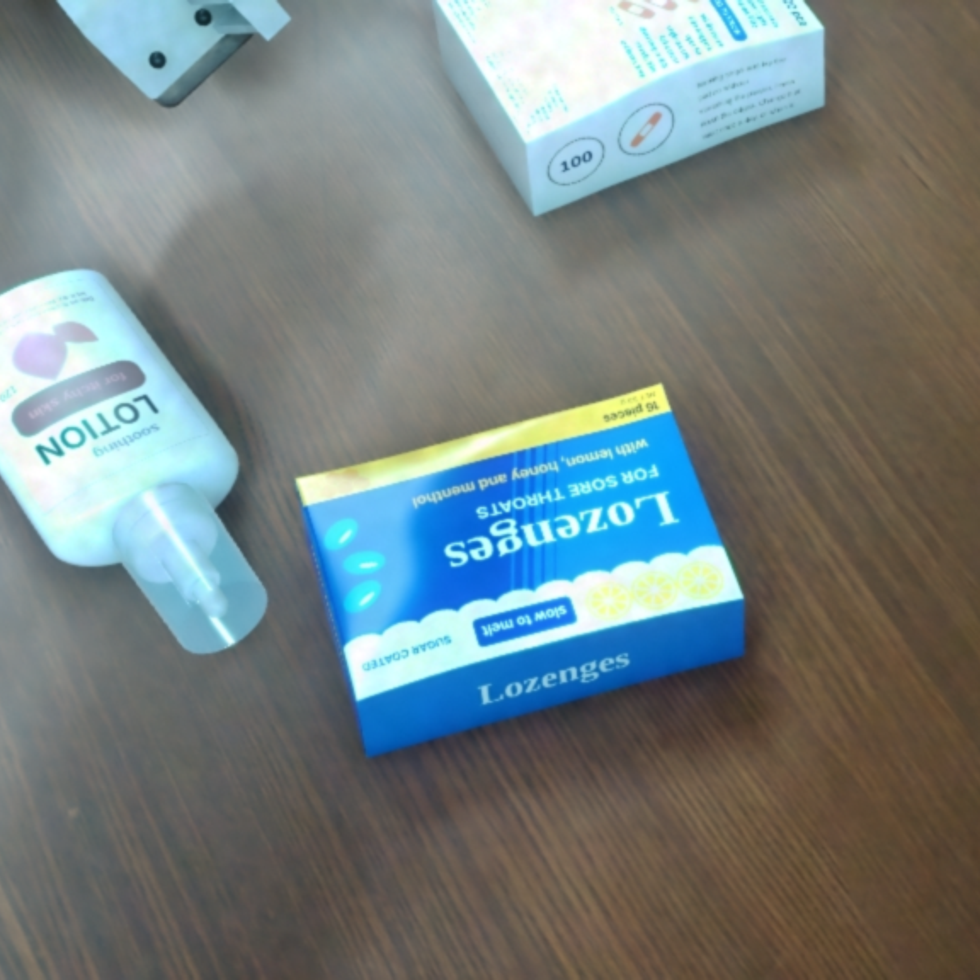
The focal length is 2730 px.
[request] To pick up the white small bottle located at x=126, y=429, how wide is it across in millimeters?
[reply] 62 millimeters
